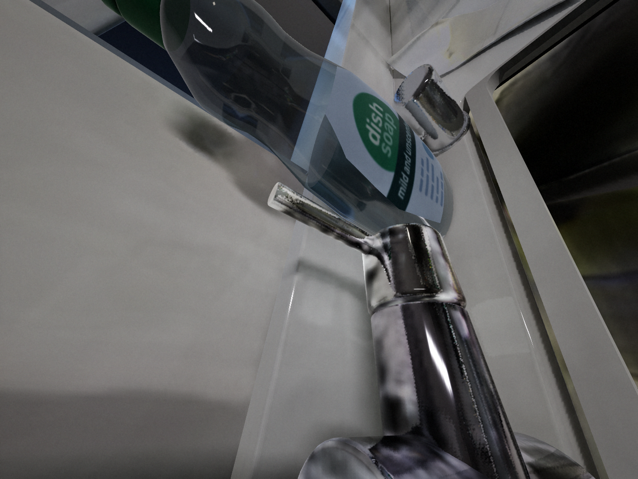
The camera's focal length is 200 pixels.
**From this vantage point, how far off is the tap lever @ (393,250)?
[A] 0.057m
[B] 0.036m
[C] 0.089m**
C

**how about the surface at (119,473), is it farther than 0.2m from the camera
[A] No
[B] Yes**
A

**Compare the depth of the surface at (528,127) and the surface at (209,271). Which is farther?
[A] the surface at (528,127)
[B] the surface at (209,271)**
A

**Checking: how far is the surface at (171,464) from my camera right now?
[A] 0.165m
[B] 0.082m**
B

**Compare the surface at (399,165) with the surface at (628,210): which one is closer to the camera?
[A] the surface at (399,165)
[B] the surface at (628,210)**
A

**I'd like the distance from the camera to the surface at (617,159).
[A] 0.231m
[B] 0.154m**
A

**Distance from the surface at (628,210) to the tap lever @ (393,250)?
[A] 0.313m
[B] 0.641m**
A

